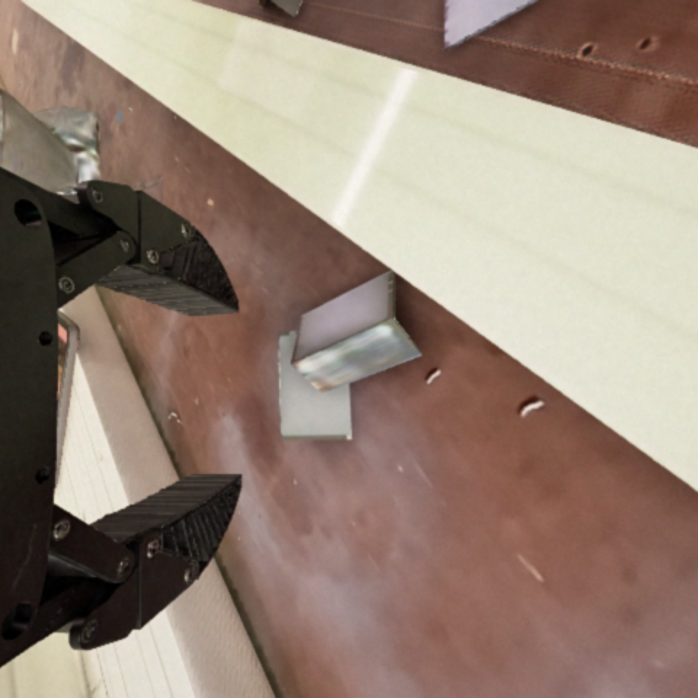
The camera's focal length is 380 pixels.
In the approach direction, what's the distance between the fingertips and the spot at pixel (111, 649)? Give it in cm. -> Measured along the approach axis, the fingertips are short of the spot at pixel (111, 649) by 8.3 centimeters.
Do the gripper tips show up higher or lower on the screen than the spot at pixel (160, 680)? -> The gripper tips are higher in the image.
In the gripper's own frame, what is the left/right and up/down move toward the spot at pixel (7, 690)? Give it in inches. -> Aligning the claw with the spot at pixel (7, 690) in the gripper's frame takes 7.7 inches left and 8.5 inches down.
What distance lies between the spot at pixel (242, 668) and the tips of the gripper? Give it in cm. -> The gap from the gripper tips to the spot at pixel (242, 668) is around 16.7 centimeters.
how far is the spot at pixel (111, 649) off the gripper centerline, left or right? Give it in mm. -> For the fingers to line up with the spot at pixel (111, 649), the hand should shift 123 millimeters left.
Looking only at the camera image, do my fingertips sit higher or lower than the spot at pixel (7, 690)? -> The fingertips are higher in the camera image.
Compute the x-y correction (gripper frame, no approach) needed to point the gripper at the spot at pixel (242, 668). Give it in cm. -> To center the spot at pixel (242, 668) on the tool axis, the gripper moves 0.6 centimeters left and 16.1 centimeters down.
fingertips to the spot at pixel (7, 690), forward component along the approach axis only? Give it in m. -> Projected onto the approach axis, the distance from the fingertips to the spot at pixel (7, 690) comes to 0.072 meters.
